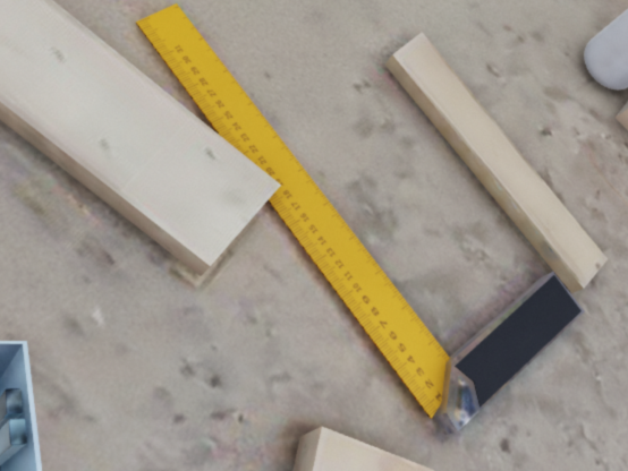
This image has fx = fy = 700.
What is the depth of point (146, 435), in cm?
40.6
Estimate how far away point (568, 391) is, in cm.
51.2
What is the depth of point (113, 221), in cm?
44.2
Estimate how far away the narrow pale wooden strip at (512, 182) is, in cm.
54.3
